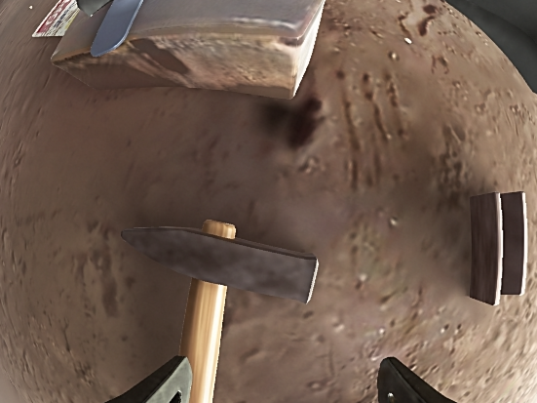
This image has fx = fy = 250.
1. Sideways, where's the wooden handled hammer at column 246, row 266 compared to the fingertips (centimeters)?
left 2.6
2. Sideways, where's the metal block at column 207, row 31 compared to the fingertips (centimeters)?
left 4.8
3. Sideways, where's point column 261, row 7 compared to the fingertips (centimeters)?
left 1.5
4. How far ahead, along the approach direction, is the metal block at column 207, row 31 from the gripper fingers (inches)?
3.3
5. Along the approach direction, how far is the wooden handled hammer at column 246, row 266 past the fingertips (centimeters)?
8.0
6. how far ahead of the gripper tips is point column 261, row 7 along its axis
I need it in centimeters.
8.8
